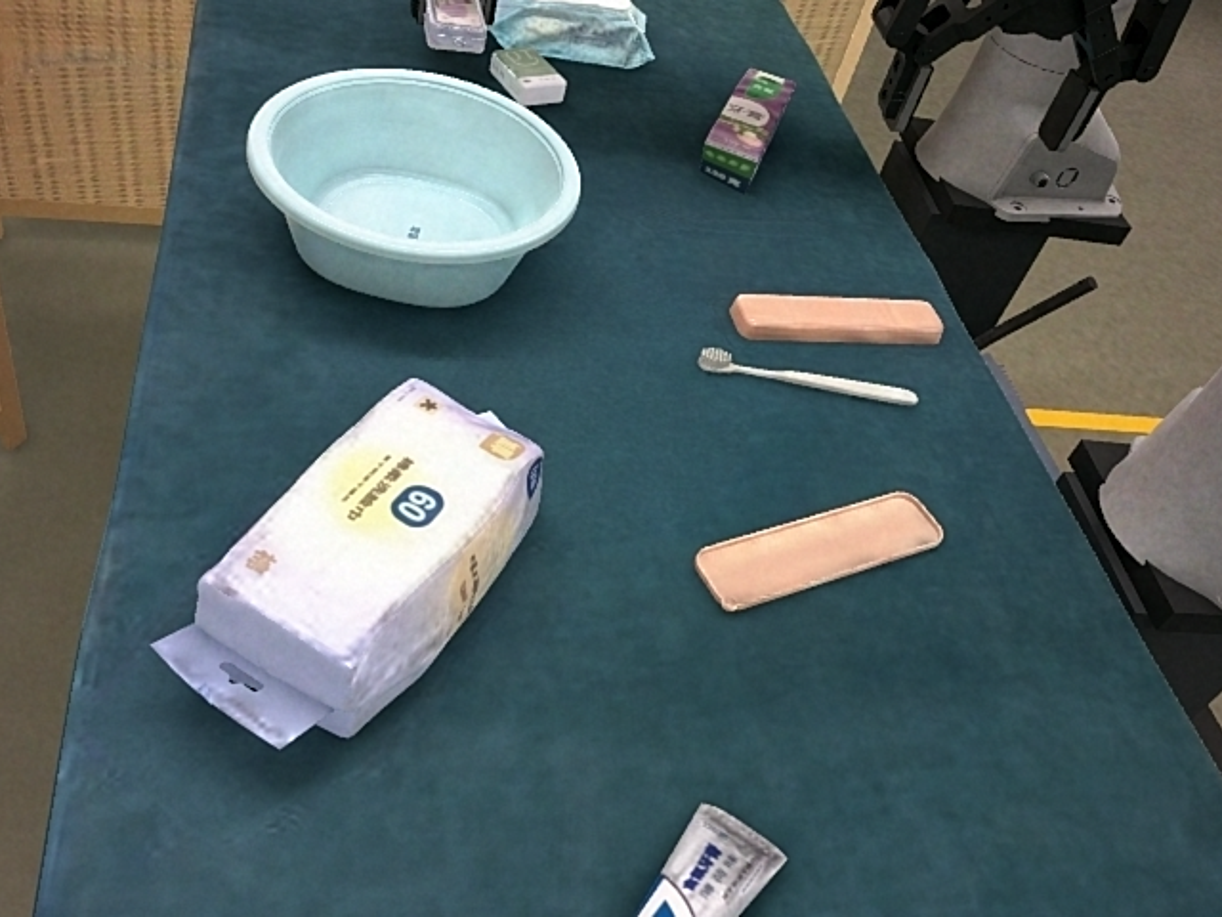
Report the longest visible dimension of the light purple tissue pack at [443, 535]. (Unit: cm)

23.7 cm

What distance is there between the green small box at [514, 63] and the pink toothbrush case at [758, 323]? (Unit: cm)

41.1 cm

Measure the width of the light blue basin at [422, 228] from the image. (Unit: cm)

24.7 cm

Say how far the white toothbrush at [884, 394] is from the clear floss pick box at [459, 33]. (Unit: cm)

54.8 cm

